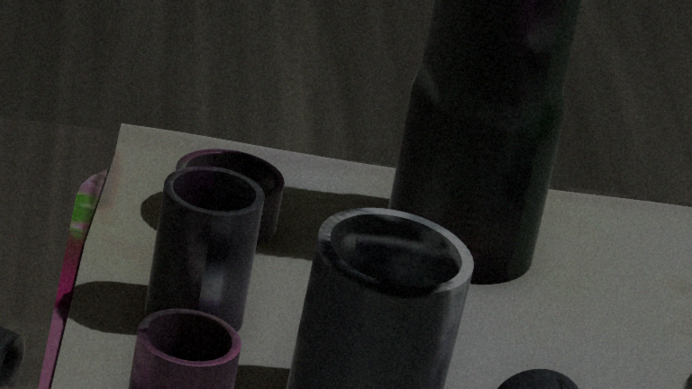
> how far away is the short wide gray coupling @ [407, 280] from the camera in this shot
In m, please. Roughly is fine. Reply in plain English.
The short wide gray coupling @ [407, 280] appears at a camera distance of 0.59 m.
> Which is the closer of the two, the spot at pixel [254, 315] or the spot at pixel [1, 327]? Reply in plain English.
When the spot at pixel [254, 315] and the spot at pixel [1, 327] are compared by distance to the camera, the closer is the spot at pixel [254, 315].
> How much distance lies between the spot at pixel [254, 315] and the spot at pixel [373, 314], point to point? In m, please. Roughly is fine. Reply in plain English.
Measured point to point, the spot at pixel [254, 315] and the spot at pixel [373, 314] are 0.07 m apart.
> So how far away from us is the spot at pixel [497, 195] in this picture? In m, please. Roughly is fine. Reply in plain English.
The distance between the camera and the spot at pixel [497, 195] comes out to 0.64 m.
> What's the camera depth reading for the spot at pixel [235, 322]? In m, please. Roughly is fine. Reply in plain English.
In this image, the depth of the spot at pixel [235, 322] is roughly 0.61 m.
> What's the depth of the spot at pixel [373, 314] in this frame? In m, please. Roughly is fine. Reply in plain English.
Seen from the camera, the spot at pixel [373, 314] lies at a depth of 0.56 m.
